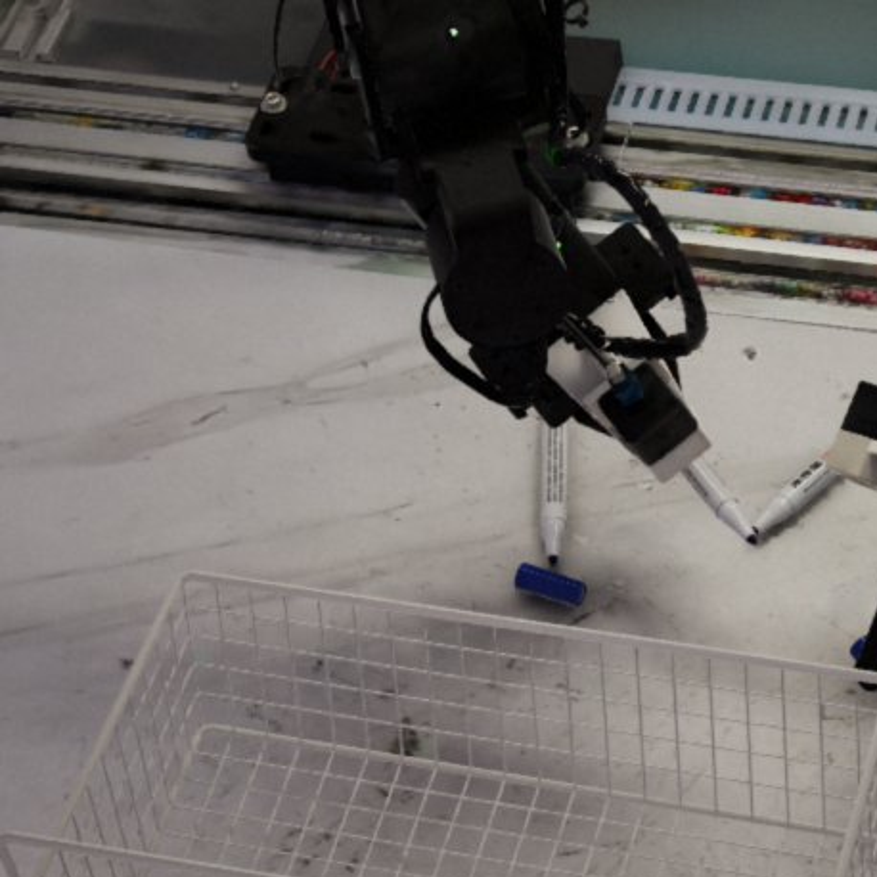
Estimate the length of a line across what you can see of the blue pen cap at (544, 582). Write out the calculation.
True size ≈ 3.7 cm
Endpoints: (515, 573), (583, 596)
Size in pixels = √((583 - 515)² + (596 - 573)²) = 72 px
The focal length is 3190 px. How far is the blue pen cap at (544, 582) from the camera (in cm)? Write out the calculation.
Distance = focal length · true size / size in pixels = 3190 · 3.7 / 72 = 163.9 cm
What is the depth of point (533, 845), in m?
1.50
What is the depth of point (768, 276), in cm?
175.8
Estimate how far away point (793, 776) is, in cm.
151.4
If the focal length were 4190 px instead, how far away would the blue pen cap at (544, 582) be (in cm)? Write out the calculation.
Distance = focal length · true size / size in pixels = 4190 · 3.7 / 72 = 215.3 cm
